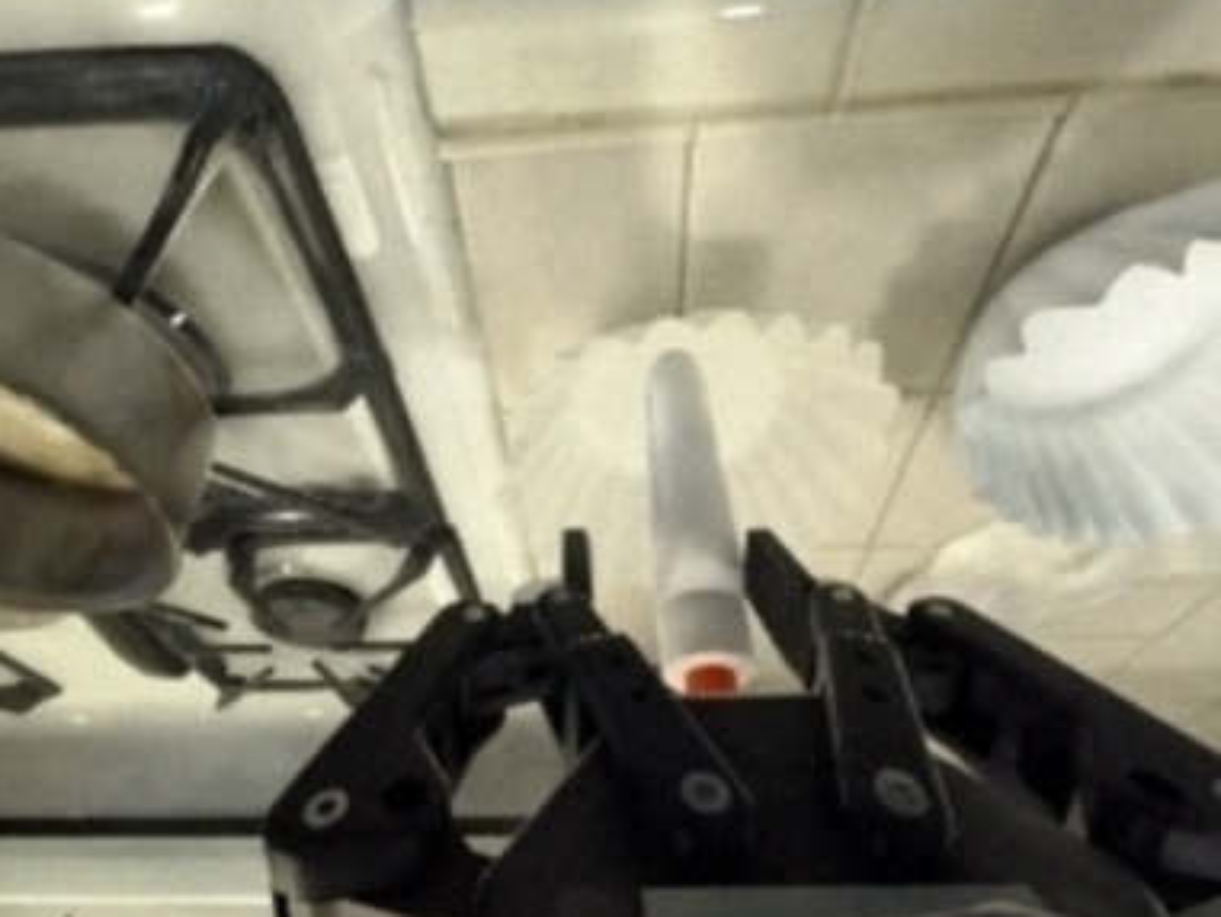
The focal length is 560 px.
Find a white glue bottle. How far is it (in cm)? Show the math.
Pixel: (684, 412)
Edges: (647, 480), (723, 474)
Size in the image = √((723 - 647)² + (480 - 474)²) = 76 px
True size ≈ 2.6 cm
Distance from the camera = focal length × true size / size in the image = 560 × 2.6 / 76 = 19.2 cm
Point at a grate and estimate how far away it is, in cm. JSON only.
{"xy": [24, 697], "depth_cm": 48.5}
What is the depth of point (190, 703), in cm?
51.9
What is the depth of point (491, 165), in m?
0.182
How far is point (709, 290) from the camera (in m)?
0.210
